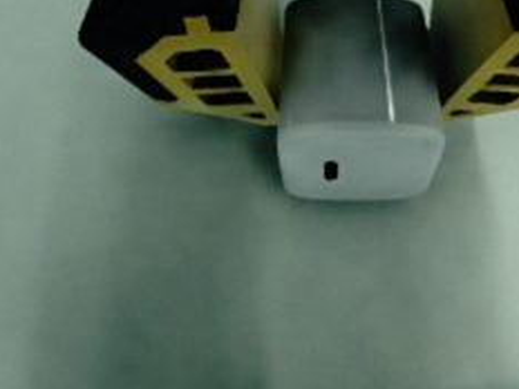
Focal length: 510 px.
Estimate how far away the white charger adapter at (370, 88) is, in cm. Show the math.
Actual span ≈ 3.4 cm
Edges: (279, 88), (435, 88)
Apparent span = 435 − 279 = 156 px
Distance from the camera = focal length × actual span ÷ apparent span = 510 × 3.4 ÷ 156 = 11.1 cm
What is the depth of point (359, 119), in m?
0.098
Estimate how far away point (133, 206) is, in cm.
13.0
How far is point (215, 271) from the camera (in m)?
0.123
